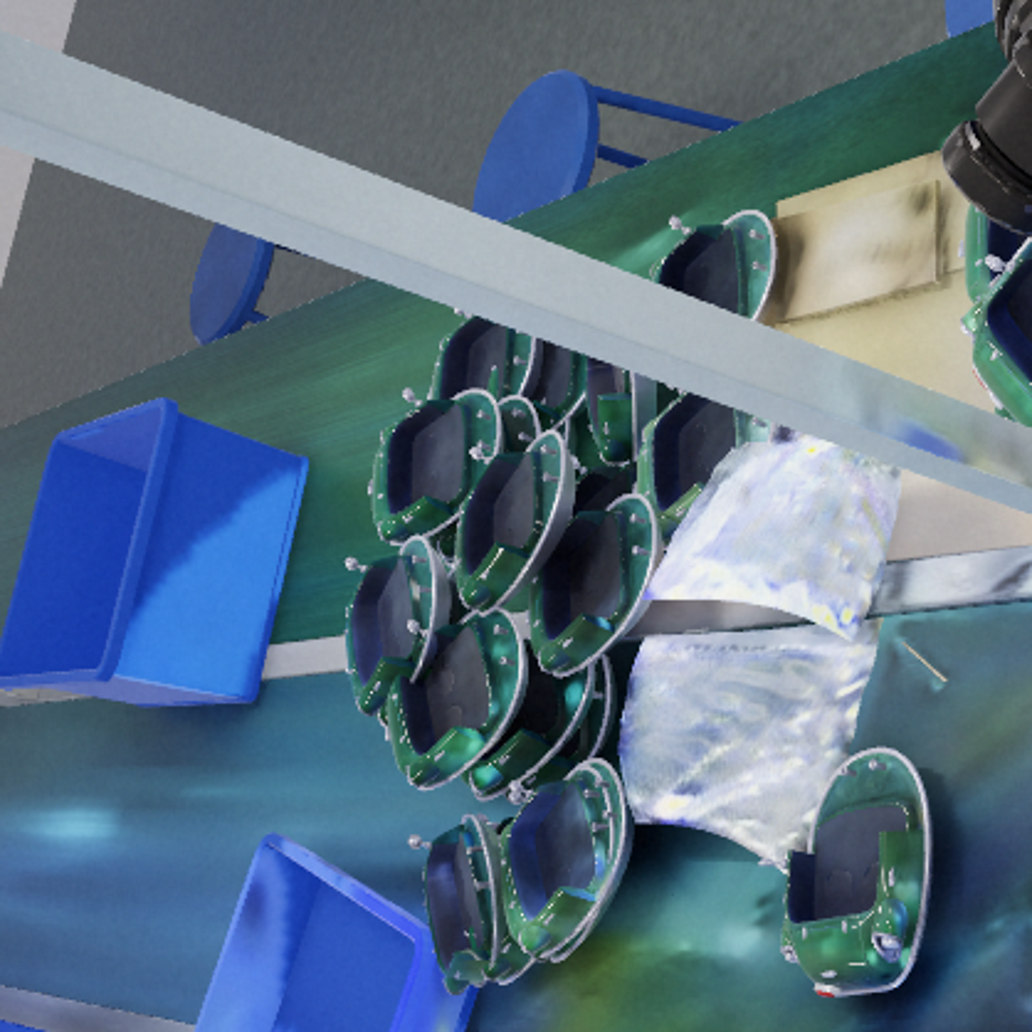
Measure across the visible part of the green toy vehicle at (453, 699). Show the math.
Physical span ≈ 17.3 cm
Edge pixels: (397, 767), (518, 624)
Span in pixels = √((518 − 397)² + (767 − 624)²) = 187 px
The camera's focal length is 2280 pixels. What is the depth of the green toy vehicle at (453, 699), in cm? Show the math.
Depth = focal length × physical span ÷ span in pixels = 2280 × 17.3 ÷ 187 = 210.9 cm
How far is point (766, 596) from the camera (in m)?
1.819
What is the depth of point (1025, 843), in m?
1.599
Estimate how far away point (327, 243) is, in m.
1.132
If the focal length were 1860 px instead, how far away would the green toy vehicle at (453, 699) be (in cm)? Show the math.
Depth = focal length × physical span ÷ span in pixels = 1860 × 17.3 ÷ 187 = 172.1 cm
